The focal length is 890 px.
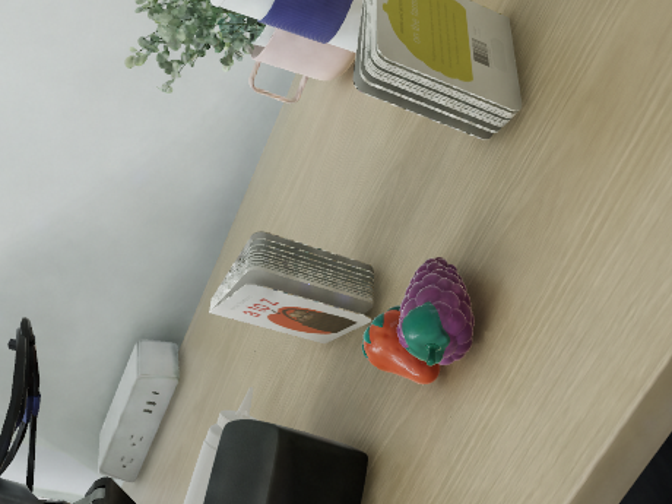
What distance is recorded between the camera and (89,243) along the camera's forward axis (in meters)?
1.135

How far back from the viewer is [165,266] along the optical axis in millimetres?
1172

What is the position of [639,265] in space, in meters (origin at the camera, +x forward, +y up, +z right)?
(0.409, -0.006, 0.139)

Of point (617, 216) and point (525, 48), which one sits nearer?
point (617, 216)

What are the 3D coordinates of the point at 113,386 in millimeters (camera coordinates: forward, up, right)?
(1244, -189, -313)

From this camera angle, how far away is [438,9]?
1.844 ft

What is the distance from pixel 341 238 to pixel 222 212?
41.7 centimetres

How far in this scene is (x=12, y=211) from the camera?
1096mm

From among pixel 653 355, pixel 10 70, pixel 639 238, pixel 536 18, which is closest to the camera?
pixel 653 355

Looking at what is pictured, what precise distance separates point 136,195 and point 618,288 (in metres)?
0.802

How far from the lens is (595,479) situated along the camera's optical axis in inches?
15.84

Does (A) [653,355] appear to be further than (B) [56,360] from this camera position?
No

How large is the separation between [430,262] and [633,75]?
0.526 feet

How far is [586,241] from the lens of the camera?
0.450 m

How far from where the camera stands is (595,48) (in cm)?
49.3

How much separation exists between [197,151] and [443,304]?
66.5cm

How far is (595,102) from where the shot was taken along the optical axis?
0.478 metres
